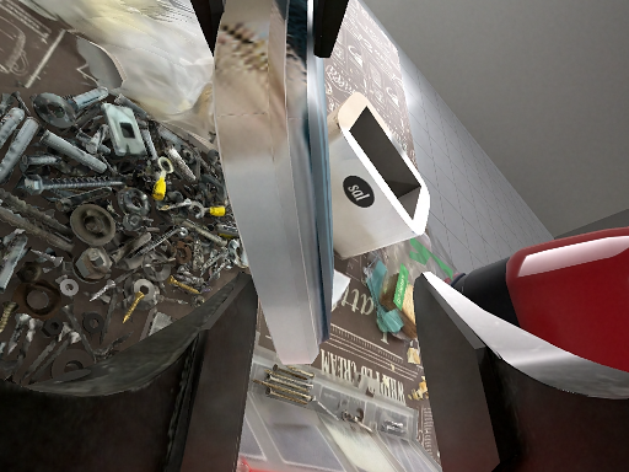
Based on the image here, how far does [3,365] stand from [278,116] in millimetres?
197

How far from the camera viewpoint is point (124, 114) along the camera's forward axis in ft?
1.033

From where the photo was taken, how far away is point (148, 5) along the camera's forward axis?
337 millimetres

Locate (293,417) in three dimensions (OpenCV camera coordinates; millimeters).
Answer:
(-16, 133, 334)

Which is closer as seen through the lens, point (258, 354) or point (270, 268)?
point (270, 268)

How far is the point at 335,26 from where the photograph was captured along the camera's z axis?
0.384 feet

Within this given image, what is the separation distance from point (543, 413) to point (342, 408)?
1.151 feet

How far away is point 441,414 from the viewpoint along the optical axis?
0.381 feet

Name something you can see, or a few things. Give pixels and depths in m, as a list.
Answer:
- light grey cylinder (17, 145): 0.257 m
- washer (127, 196): 0.297 m
- screw (116, 289): 0.277 m

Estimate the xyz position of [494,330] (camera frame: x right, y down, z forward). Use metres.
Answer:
(0.037, 0.019, 0.092)

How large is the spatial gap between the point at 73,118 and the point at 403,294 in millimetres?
370

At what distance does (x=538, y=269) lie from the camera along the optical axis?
1770 mm

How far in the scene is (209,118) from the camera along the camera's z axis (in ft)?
1.135

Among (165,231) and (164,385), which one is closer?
(164,385)

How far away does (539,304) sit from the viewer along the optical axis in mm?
1707

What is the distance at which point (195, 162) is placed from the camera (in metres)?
0.359

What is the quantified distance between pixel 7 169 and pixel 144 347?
21.5 centimetres

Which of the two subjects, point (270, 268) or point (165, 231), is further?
point (165, 231)
